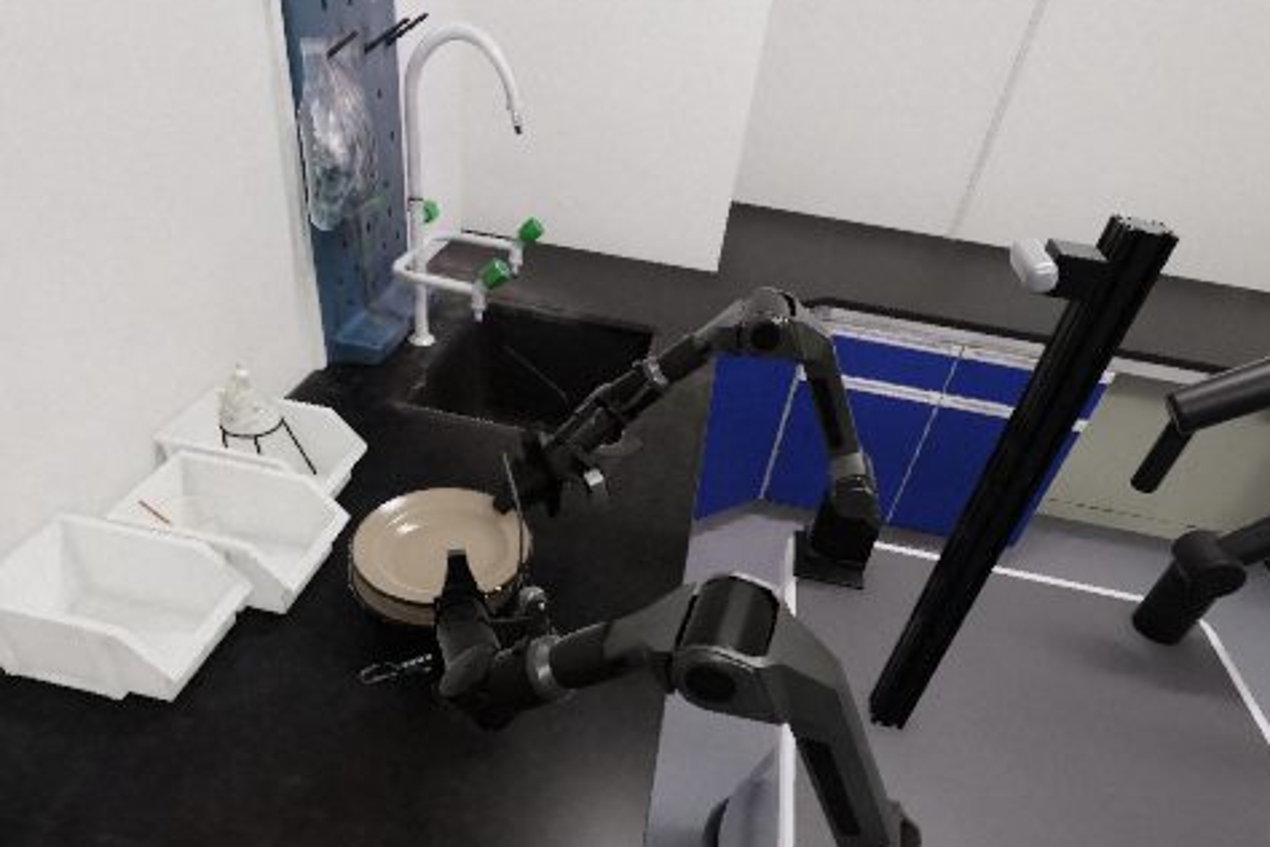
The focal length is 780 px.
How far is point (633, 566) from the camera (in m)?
1.157
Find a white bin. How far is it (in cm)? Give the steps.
Pixel: (274, 534)
Endpoints: (160, 466), (315, 573)
Span in the image = sqrt((315 - 160)^2 + (573 - 466)^2) = 188 px
True span ≈ 24.2 cm
Distance from the camera = focal length * true span / span in the image = 780 * 24.2 / 188 = 100.4 cm
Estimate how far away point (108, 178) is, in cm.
91.5
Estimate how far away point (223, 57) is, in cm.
107.0
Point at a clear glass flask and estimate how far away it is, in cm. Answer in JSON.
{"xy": [239, 414], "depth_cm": 108.3}
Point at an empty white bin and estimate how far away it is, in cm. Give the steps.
Pixel: (44, 615)
Endpoints: (81, 688), (120, 524)
Span in the image = sqrt((120 - 81)^2 + (688 - 524)^2) = 169 px
True span ≈ 19.3 cm
Distance from the camera = focal length * true span / span in the image = 780 * 19.3 / 169 = 89.1 cm
